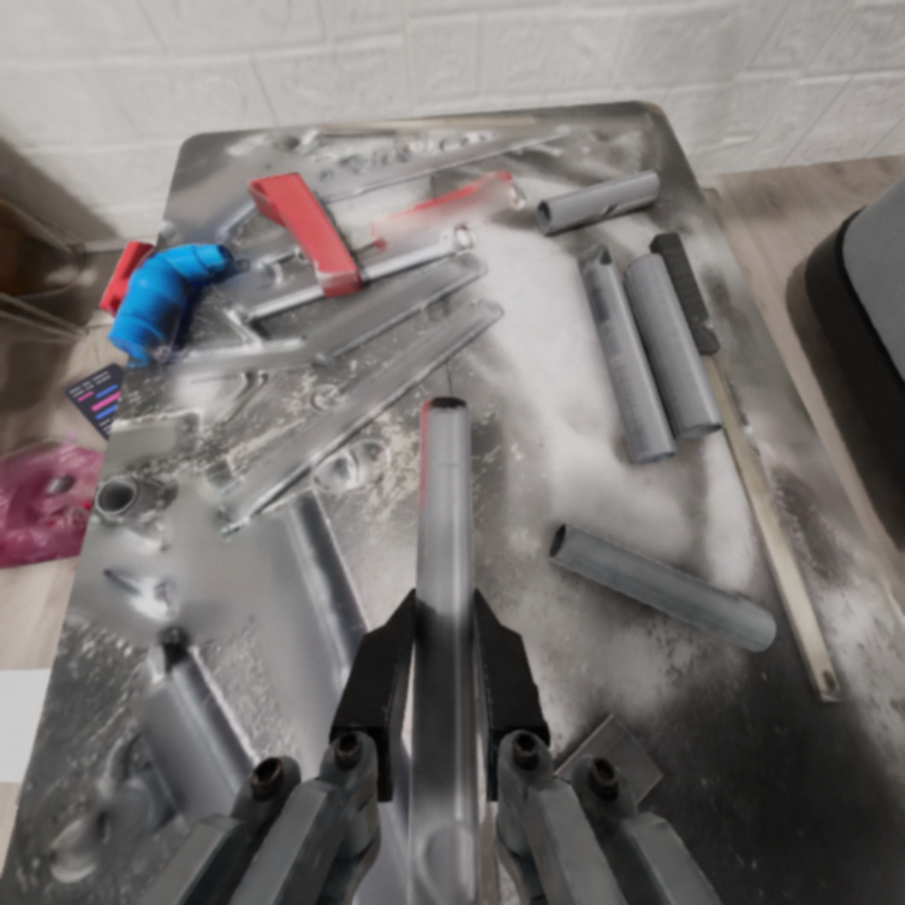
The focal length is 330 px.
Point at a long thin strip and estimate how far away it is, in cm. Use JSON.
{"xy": [820, 669], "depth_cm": 16.6}
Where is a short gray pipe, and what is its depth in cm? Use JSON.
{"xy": [645, 183], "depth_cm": 25.0}
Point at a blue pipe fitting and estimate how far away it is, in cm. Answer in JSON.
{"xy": [135, 300], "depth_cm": 20.8}
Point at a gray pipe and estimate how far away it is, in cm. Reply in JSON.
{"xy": [431, 861], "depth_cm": 9.3}
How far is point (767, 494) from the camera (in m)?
0.193
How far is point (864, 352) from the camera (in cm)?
41.3
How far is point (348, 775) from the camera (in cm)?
5.9
